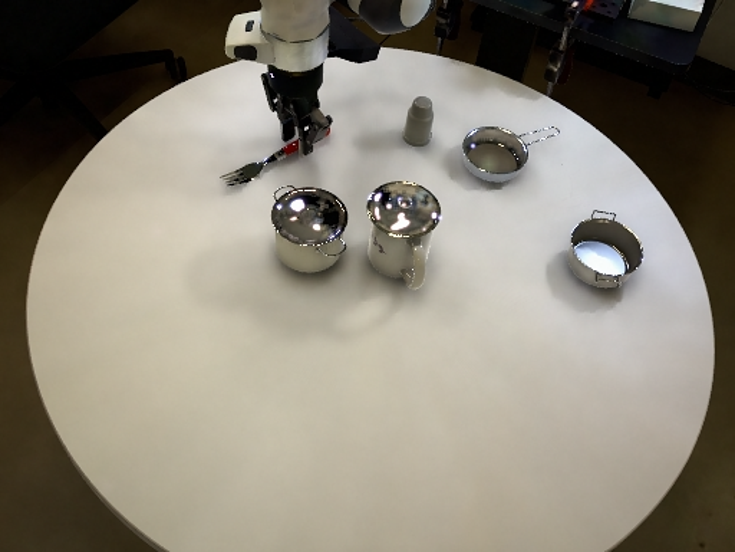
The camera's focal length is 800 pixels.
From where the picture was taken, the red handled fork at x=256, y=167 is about 116.4 cm away.
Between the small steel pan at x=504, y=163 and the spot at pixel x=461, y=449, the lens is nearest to the spot at pixel x=461, y=449.
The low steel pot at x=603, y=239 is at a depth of 114.4 cm.
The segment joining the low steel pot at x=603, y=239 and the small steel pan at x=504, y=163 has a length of 19.1 cm.
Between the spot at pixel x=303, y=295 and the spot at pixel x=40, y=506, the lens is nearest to the spot at pixel x=303, y=295.
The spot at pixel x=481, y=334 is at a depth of 103.6 cm.
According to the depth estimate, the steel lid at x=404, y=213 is 100.4 cm from the camera.
